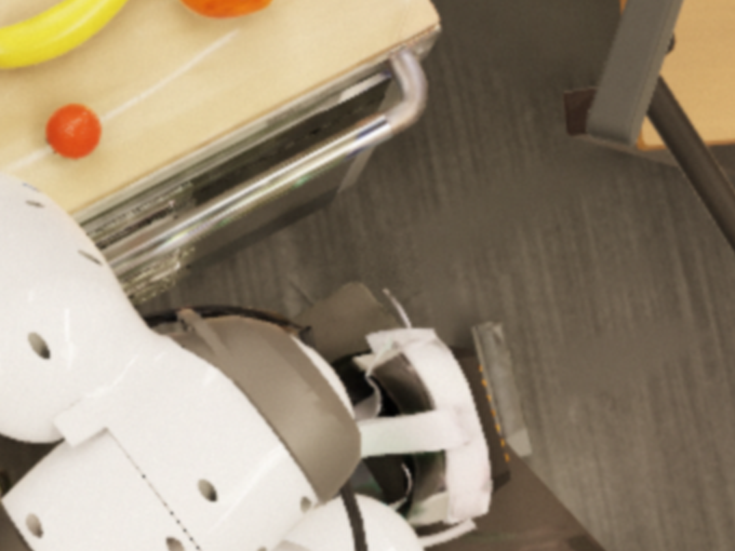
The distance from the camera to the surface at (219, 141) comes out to 4.8 feet.
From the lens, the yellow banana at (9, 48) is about 4.5 feet away.
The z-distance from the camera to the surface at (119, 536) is 2.6 feet.
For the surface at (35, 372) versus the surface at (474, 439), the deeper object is the surface at (474, 439).
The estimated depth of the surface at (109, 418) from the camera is 2.7 feet.
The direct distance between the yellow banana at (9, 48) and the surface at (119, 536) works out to 2.2 feet.
